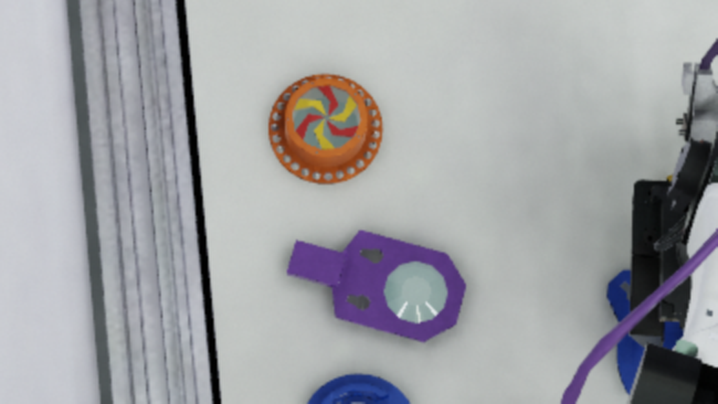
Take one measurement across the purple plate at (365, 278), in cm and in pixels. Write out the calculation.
True span ≈ 11.9 cm
Endpoints: (290, 257), (460, 305)
Span in pixels = sqrt((460 - 290)^2 + (305 - 257)^2) = 177 px
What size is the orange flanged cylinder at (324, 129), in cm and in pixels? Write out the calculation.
True span ≈ 7.9 cm
Endpoints: (286, 168), (365, 89)
Span in pixels = sqrt((365 - 286)^2 + (168 - 89)^2) = 112 px
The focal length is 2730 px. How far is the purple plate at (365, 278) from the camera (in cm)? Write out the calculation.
Distance = focal length * true span / span in pixels = 2730 * 11.9 / 177 = 183.5 cm
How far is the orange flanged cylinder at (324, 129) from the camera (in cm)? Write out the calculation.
Distance = focal length * true span / span in pixels = 2730 * 7.9 / 112 = 192.6 cm
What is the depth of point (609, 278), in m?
1.873
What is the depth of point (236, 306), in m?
1.879
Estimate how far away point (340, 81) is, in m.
1.894
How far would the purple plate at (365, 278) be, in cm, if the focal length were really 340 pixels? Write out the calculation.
Distance = focal length * true span / span in pixels = 340 * 11.9 / 177 = 22.9 cm
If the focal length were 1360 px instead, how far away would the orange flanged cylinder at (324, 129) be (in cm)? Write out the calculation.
Distance = focal length * true span / span in pixels = 1360 * 7.9 / 112 = 95.9 cm
